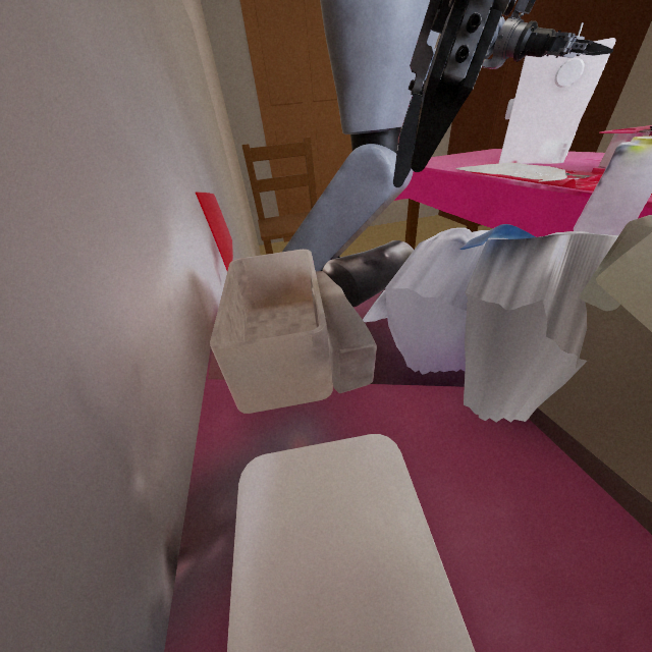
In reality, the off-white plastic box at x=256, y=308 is 67 mm wide.
